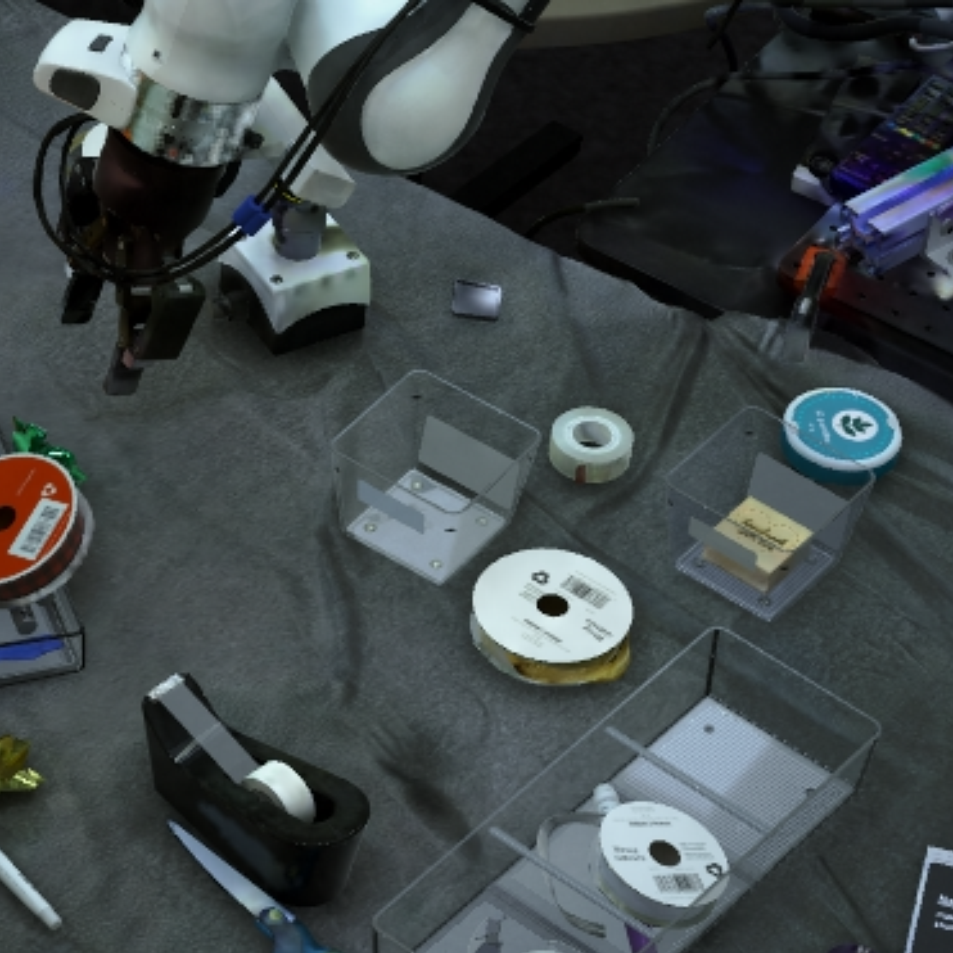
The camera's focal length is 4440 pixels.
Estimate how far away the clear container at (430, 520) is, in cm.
290.5
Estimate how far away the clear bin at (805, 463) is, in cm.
290.5
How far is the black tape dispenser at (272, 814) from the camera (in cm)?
268.9
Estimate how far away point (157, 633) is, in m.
2.734
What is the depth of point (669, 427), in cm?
290.4
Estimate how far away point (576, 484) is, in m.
2.864
